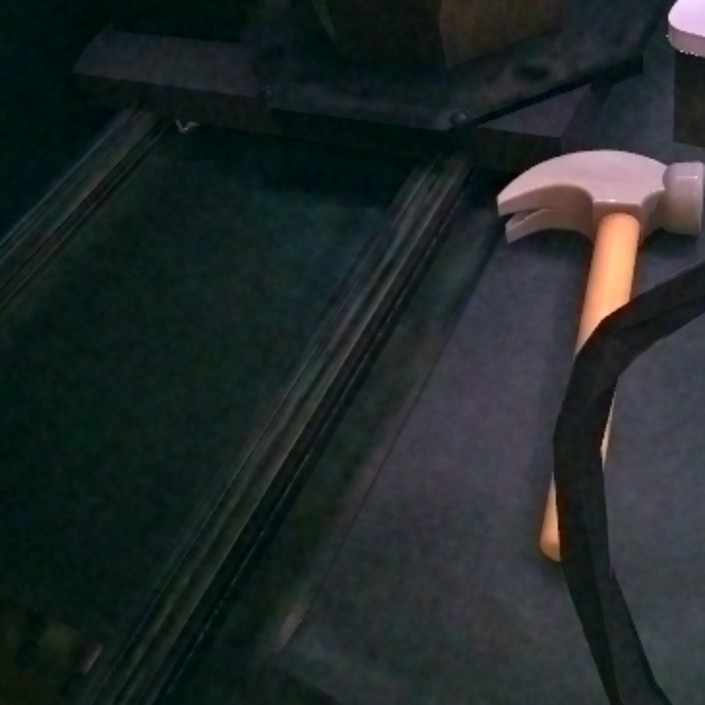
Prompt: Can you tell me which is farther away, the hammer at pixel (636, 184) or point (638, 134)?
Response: Point (638, 134)

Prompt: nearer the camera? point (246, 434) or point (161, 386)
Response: Point (246, 434)

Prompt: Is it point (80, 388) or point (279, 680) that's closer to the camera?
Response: Point (279, 680)

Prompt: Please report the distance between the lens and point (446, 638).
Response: 10.0 inches

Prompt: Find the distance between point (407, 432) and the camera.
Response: 11.9 inches

